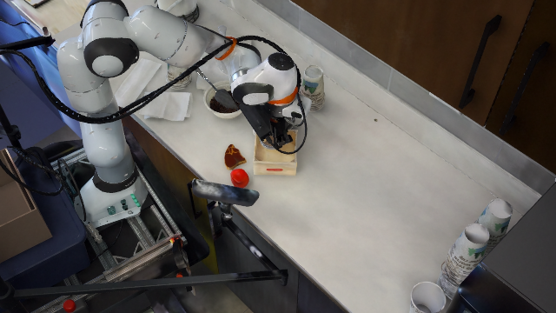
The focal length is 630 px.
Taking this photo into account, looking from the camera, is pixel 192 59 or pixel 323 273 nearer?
pixel 192 59

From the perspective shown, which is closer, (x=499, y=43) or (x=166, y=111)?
(x=499, y=43)

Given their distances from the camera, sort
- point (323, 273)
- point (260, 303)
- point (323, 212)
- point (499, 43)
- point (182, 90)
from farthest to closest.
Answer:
point (260, 303)
point (182, 90)
point (323, 212)
point (323, 273)
point (499, 43)

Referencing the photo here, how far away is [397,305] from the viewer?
1.719 metres

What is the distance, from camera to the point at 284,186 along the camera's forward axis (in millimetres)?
1956

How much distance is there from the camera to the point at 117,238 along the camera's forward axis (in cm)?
191.7

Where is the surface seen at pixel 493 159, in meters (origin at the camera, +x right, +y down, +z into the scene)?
(0.637, 0.009, 1.870)

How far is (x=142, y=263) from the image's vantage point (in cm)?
185.8

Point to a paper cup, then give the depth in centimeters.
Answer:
[428,292], 166.4 centimeters

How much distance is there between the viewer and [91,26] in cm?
144.3

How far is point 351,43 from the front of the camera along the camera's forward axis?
2.055 m

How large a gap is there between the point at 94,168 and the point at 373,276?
98.7cm

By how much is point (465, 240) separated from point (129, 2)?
5.305 feet

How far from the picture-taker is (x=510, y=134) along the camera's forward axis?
1265 mm

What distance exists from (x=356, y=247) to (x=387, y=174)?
0.284 metres

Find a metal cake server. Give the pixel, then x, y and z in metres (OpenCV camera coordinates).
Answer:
(226, 102), at (-0.174, -0.182, 2.129)

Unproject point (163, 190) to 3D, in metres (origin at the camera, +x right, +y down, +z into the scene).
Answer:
(-0.371, 0.112, 2.061)

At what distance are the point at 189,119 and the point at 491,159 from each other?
3.172 feet

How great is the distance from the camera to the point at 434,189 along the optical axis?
194.9 cm
